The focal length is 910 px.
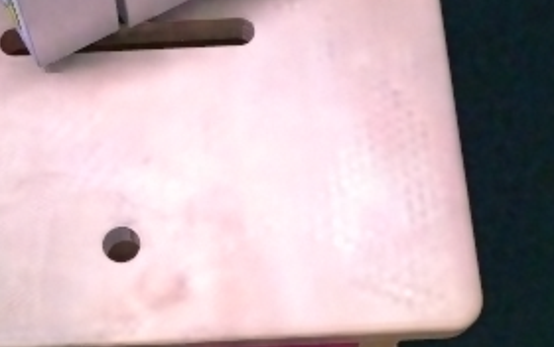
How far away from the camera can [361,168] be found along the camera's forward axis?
207 mm

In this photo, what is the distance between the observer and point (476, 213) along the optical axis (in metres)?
0.32

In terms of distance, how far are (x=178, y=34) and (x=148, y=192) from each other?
0.149 feet

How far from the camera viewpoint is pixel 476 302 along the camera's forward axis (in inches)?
7.71

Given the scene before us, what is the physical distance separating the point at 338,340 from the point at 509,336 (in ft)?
0.43

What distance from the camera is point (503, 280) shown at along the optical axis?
315 mm

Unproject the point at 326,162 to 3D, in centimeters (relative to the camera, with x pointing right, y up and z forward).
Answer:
(1.1, 0.2, 20.7)

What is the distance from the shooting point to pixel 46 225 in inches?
7.72

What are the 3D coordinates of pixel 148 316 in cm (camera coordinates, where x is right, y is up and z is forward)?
(-2.7, -3.0, 18.9)

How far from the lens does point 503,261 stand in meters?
0.32

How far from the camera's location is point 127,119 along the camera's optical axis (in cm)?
20.8

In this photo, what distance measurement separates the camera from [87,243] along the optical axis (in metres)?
0.20

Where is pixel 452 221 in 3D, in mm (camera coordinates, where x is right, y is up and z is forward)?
(38, -11, 203)

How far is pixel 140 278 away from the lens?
0.19 metres
